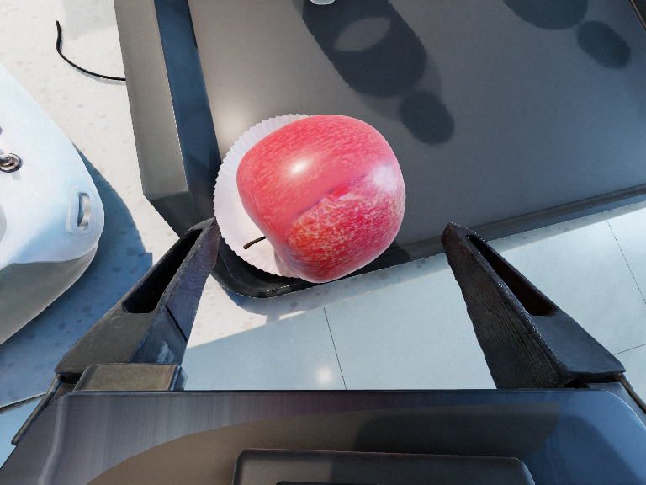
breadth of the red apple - 7.0 centimeters
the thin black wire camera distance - 19.4 centimeters
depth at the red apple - 10.2 centimeters
